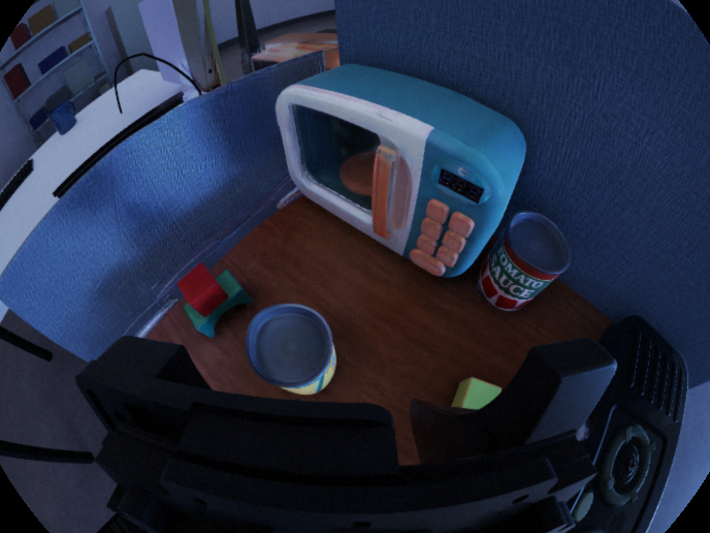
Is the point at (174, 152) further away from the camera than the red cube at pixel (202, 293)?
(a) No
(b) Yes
(b)
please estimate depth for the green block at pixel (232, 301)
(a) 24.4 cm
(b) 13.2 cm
(a)
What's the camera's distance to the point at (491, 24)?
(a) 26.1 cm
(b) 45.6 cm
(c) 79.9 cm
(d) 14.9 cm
(d)
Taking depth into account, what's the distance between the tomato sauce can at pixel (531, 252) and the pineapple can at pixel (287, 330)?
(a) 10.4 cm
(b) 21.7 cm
(b)
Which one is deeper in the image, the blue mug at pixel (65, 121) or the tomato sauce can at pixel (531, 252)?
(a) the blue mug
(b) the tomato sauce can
(a)
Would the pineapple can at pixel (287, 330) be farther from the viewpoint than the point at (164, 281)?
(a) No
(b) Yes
(a)
